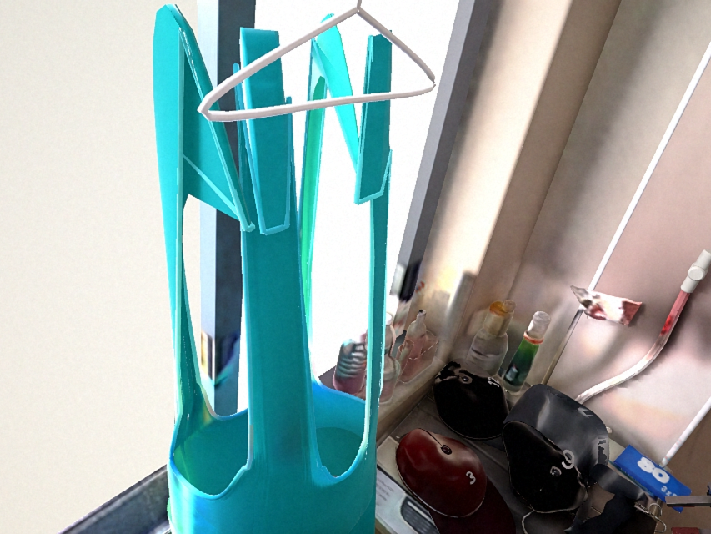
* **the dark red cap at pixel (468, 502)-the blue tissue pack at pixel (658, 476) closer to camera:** The dark red cap.
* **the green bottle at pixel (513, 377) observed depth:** 113 centimeters.
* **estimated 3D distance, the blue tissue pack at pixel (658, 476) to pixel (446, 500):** 46 centimeters.
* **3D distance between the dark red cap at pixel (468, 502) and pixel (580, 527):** 21 centimeters.
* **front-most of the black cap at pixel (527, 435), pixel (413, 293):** The black cap at pixel (527, 435).
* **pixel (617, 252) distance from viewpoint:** 95 centimeters.
